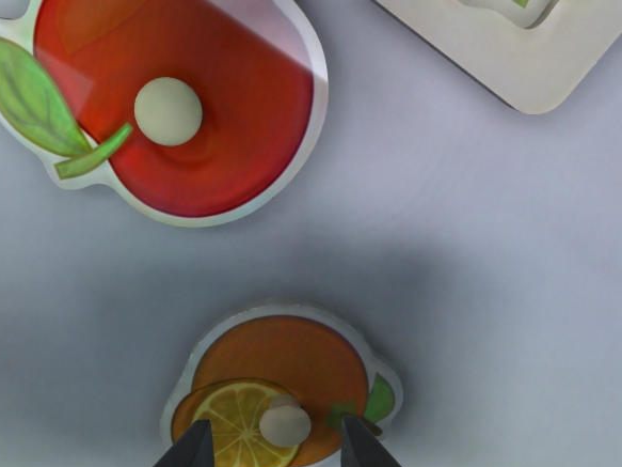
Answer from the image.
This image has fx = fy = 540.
[request] Is the target, the spot at pixel (26, 265), left or right of where the fingers are? Tell me briefly.
[reply] Left!
[request] Which is nearer to the fingers' tips: the spot at pixel (244, 364) or the spot at pixel (428, 143)? Answer in a sentence.
[reply] Closest is the spot at pixel (244, 364).
[request] distance from camera to the spot at pixel (26, 265)? Round it. Tell me briefly.
[reply] Around 5 inches.
